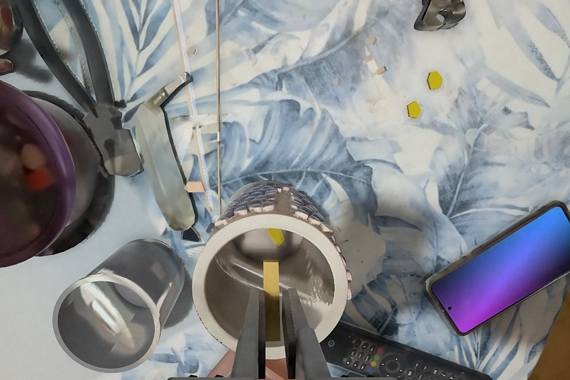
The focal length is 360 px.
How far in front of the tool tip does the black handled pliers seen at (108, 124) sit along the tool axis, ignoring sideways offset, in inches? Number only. 6.4
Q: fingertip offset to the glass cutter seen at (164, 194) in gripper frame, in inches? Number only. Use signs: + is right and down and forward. [-3.7, -1.3, 5.8]
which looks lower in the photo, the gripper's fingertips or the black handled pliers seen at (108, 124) the gripper's fingertips
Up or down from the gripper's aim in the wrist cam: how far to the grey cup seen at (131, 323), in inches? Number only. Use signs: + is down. 3.5
